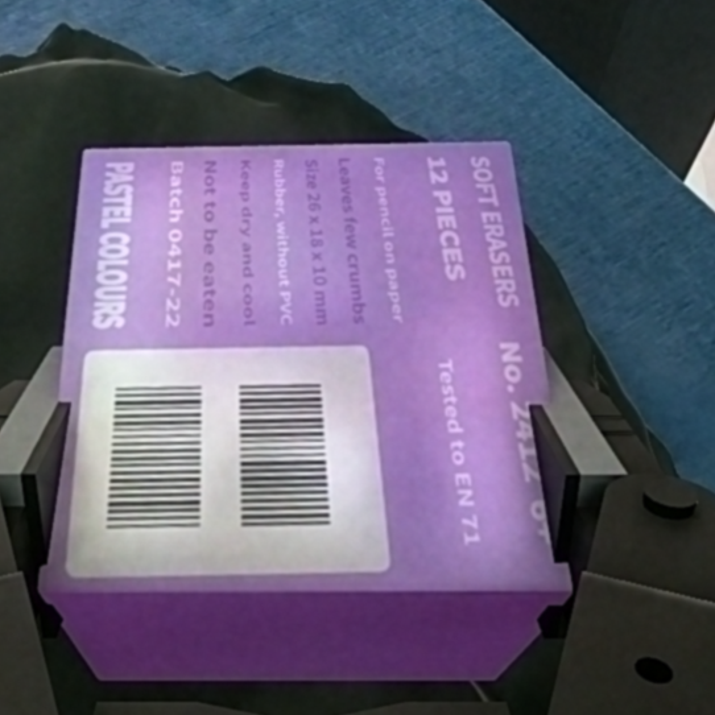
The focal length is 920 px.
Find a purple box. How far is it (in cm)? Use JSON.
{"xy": [385, 433], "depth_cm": 11.0}
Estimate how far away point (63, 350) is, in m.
0.117
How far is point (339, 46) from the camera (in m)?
0.401
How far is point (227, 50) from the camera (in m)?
0.401
